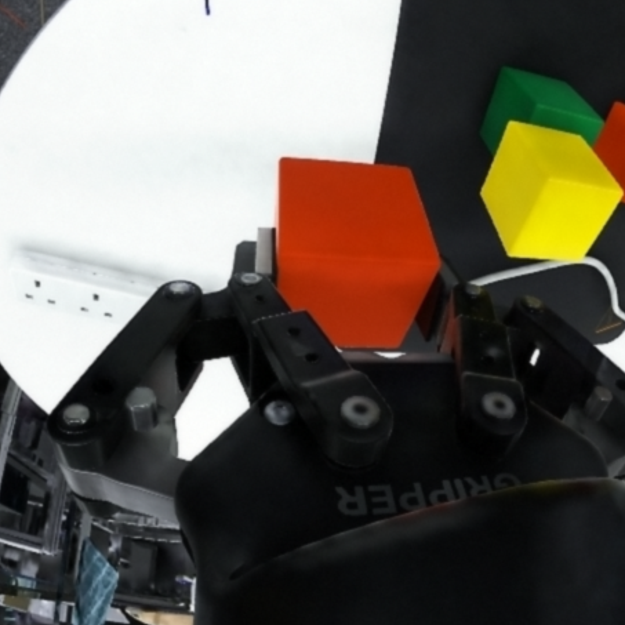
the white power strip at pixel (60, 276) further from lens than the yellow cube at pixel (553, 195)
yes
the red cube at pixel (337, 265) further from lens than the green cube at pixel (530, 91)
no
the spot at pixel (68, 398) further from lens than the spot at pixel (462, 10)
no
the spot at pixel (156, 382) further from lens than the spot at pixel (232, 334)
no
